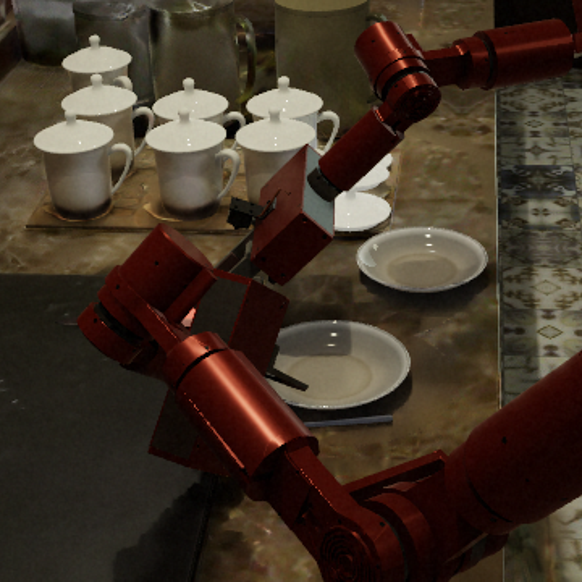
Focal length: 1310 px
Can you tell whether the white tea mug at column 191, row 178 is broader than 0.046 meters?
yes

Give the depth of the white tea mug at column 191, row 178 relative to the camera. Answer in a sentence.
The z-distance from the camera to the white tea mug at column 191, row 178 is 1.58 meters.

